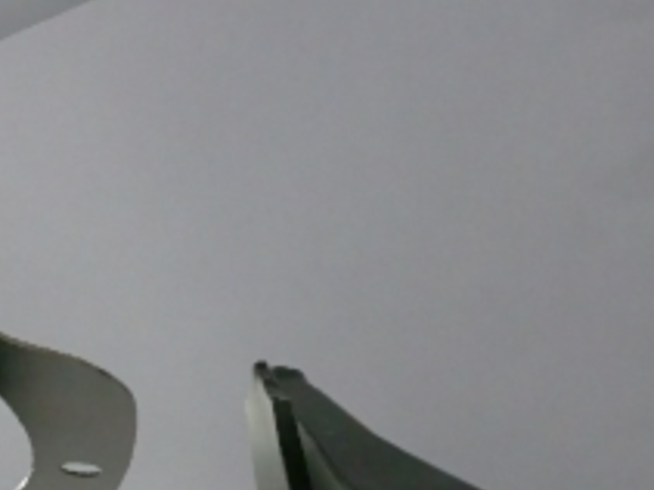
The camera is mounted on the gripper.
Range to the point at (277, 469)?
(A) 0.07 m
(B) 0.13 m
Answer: B
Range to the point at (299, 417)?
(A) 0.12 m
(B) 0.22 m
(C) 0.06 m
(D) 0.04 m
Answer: A
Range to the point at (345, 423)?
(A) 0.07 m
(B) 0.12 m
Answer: B
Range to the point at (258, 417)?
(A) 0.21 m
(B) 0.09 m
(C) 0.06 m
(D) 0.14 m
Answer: D
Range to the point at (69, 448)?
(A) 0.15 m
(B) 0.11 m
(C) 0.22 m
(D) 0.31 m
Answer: A
